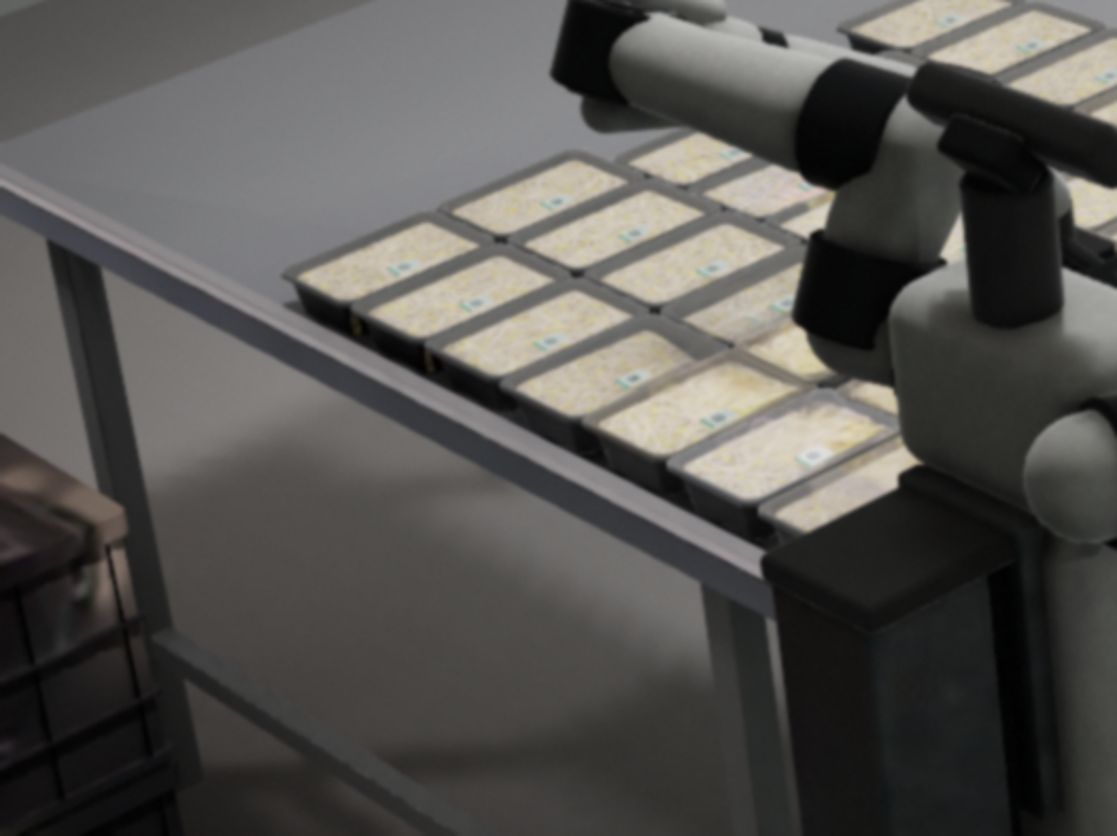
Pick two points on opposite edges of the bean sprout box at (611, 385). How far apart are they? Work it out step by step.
Physical span ≈ 18.8 cm
Edges: (526, 424), (714, 339)
Span in the image = √((714 − 526)² + (424 − 339)²) = 206 px
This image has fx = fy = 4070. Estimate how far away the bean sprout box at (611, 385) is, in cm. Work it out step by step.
Depth = focal length × physical span ÷ span in the image = 4070 × 18.8 ÷ 206 = 371.4 cm
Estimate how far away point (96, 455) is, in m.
4.53
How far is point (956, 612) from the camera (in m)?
2.55
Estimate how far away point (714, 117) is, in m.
2.73
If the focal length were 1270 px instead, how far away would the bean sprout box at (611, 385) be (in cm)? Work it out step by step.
Depth = focal length × physical span ÷ span in the image = 1270 × 18.8 ÷ 206 = 115.9 cm
